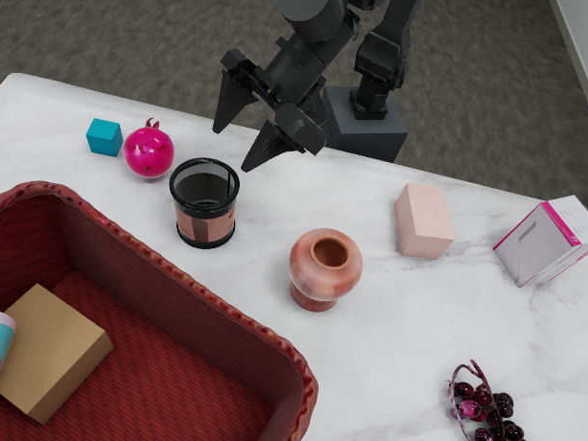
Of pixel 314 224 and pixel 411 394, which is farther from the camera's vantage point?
pixel 314 224

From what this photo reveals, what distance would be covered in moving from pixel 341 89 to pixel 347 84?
4.288 feet

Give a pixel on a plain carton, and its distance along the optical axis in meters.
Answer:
(55, 357), 0.442 meters

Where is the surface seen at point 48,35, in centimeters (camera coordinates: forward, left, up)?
(199.6, 114.8, 86.1)

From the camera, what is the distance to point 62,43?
1.980 meters

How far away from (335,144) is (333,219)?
0.222 meters

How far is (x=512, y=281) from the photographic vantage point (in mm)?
678

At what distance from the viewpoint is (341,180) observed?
747 millimetres

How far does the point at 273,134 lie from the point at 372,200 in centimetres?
29.5

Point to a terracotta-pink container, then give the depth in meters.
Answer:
(334, 255), 0.583 meters

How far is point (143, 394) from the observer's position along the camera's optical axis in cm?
48.6

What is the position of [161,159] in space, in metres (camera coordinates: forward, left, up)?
(0.638, 0.199, 0.091)

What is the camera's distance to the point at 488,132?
6.865ft

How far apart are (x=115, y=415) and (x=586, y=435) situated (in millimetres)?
588

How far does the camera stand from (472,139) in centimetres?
204.3

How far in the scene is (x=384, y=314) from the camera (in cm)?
60.5

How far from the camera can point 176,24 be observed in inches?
87.12

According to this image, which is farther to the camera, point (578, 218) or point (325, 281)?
point (578, 218)

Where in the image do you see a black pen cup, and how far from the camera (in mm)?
[197,223], 570 mm

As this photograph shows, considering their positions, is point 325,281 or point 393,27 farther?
point 393,27
